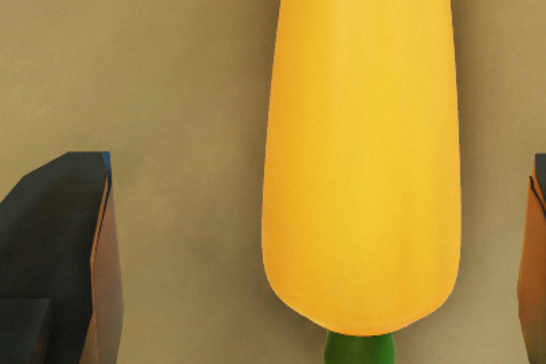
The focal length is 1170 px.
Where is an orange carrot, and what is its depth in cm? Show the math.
Pixel: (341, 241)
Opposite edges: (277, 21), (451, 21)
Size in pixels = 451 − 277 = 174 px
Actual size ≈ 2.5 cm
Distance from the camera = focal length × actual size ÷ size in pixels = 1170 × 2.5 ÷ 174 = 16.8 cm
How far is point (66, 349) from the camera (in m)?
0.117
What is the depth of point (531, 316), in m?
0.146
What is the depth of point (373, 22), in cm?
16.0
